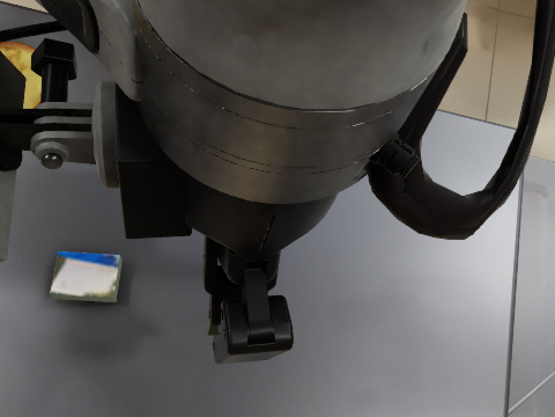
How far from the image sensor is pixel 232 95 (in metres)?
0.14

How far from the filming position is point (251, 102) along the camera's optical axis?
5.42 inches

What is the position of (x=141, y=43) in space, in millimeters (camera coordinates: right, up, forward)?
(-35, 43, 153)

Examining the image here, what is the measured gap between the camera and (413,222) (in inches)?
9.01

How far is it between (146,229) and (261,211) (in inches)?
2.17

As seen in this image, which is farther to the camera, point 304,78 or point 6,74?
point 6,74

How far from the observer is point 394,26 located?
0.401ft

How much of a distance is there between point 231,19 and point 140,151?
0.248ft

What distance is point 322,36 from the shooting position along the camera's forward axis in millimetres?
121

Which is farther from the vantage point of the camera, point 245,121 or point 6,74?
point 6,74

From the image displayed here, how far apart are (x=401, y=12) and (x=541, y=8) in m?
0.17

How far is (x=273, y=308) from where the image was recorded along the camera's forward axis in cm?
24.4

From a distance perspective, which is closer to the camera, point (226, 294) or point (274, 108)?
point (274, 108)

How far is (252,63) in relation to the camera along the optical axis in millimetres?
129

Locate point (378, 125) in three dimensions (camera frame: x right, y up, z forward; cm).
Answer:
(2.6, 2.1, 15.4)

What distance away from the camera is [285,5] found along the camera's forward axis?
0.377 feet

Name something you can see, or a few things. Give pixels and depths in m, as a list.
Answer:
- small white block [98,286]: 0.451 m

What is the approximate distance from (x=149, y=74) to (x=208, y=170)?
0.03 metres
